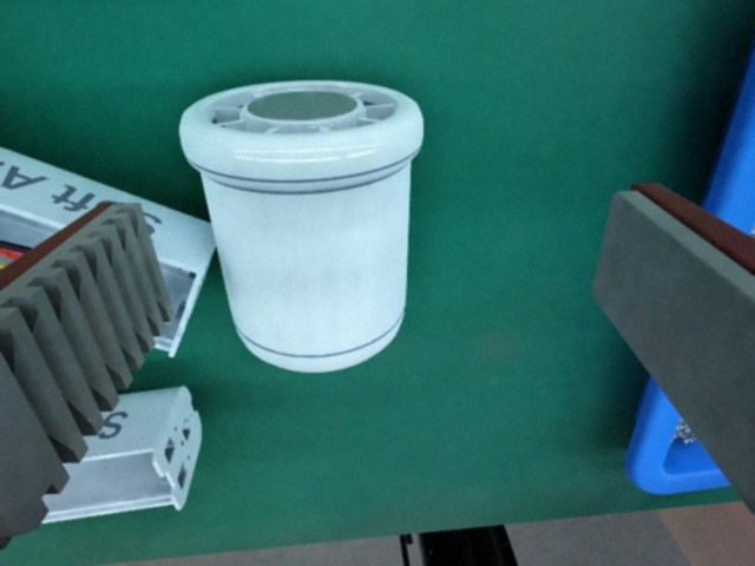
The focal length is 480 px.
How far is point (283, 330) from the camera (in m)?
0.118
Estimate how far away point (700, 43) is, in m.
0.141
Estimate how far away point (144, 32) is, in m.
0.126
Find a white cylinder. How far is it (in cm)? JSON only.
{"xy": [321, 217], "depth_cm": 10.1}
